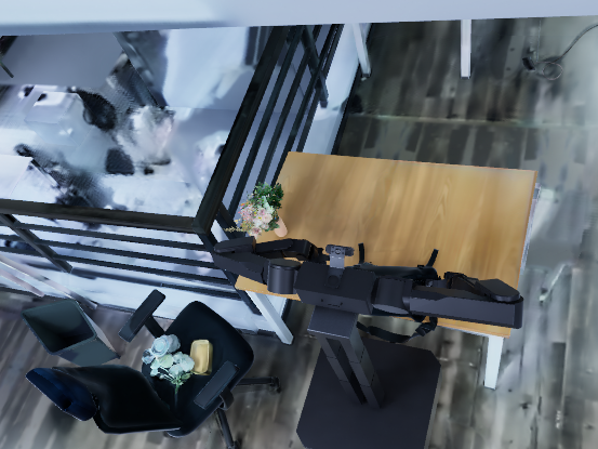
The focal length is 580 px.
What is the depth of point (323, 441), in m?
2.754
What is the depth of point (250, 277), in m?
2.184
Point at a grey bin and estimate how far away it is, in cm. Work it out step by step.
Location: (90, 347)
Opposite edges: (47, 352), (91, 319)
Apparent size = √((91 - 47)² + (352 - 319)²) = 55 px
Physical size ≈ 31.5 cm
Depth = focal length × physical size / apparent size = 580 × 31.5 / 55 = 332.2 cm
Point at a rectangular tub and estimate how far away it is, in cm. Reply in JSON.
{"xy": [203, 362], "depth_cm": 288.4}
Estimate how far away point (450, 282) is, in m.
2.093
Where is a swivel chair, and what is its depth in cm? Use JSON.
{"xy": [118, 405], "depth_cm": 260.9}
